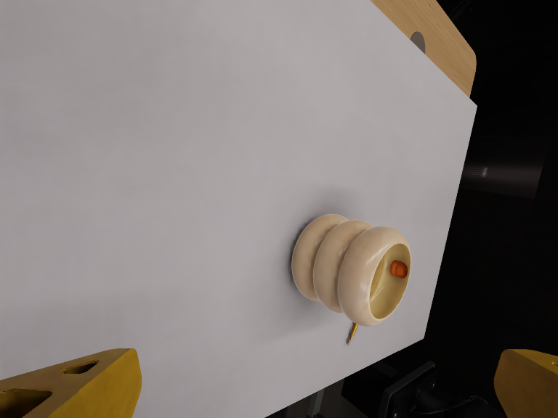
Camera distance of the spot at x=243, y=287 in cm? 31.4 centimetres
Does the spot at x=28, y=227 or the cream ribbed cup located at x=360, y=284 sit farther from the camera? the cream ribbed cup located at x=360, y=284
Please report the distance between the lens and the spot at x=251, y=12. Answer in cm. 26.4 centimetres
